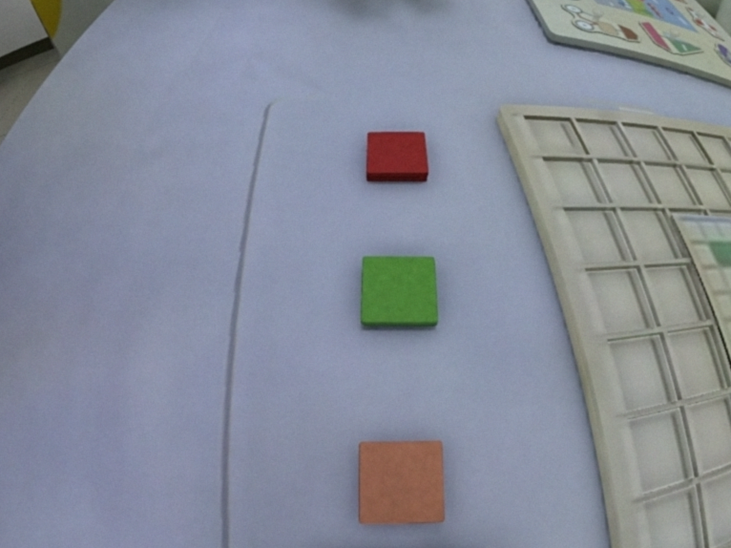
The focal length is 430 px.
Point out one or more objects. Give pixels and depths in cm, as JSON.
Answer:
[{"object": "red square tile", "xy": [400, 154], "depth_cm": 18.0}, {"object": "orange square tile", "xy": [398, 466], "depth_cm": 12.1}]

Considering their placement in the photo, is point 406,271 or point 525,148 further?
point 525,148

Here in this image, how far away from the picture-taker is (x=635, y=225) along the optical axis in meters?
0.160

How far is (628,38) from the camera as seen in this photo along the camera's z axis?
0.239 metres

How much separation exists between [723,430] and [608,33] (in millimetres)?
263

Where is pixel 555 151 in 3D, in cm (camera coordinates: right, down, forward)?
(8.7, -5.8, 18.2)

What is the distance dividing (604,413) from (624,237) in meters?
0.077

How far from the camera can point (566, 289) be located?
0.144 metres

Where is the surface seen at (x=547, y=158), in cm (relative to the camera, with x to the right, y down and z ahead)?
(8.0, -5.3, 17.7)

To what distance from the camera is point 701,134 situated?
191mm

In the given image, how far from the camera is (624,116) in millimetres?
193

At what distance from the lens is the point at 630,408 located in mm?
123

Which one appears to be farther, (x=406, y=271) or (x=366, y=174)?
(x=366, y=174)

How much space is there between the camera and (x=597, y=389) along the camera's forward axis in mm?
124

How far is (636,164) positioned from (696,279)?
0.216 ft

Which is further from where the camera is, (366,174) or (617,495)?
(366,174)

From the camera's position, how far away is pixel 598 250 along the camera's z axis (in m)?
0.154

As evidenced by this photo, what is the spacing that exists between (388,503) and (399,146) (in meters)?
0.140
